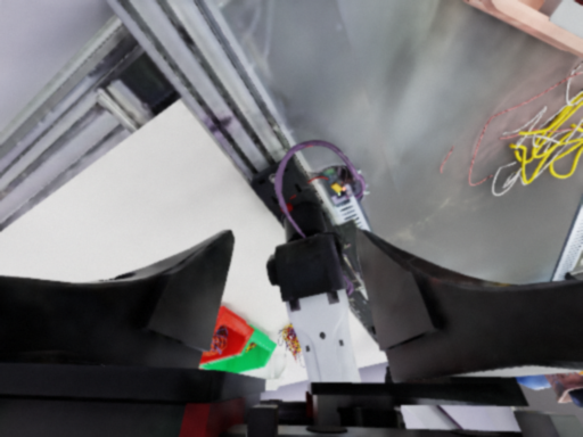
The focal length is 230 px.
Query: Of pixel (253, 35) and pixel (548, 74), is the latter farther from the camera? (Y/N)
Result: Y
Query: Can you tell if pixel (141, 142) is closer to the camera than pixel (62, 288)? (Y/N)
Result: N
Query: Can you see whether pixel (50, 135) or pixel (26, 68) is farther from the camera?
Result: pixel (50, 135)
Query: depth of pixel (148, 49)
Result: 23.5 cm
